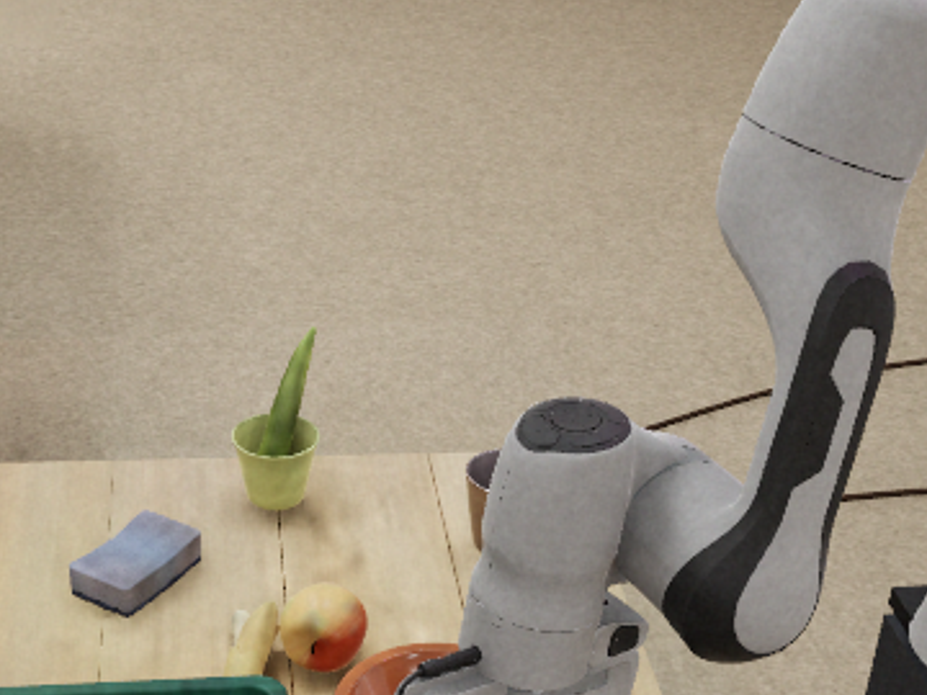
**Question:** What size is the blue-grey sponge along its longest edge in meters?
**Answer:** About 0.12 metres.

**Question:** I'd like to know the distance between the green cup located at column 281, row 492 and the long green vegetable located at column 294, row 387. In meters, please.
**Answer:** About 0.10 metres.

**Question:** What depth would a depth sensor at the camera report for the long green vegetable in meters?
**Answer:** About 1.63 metres.

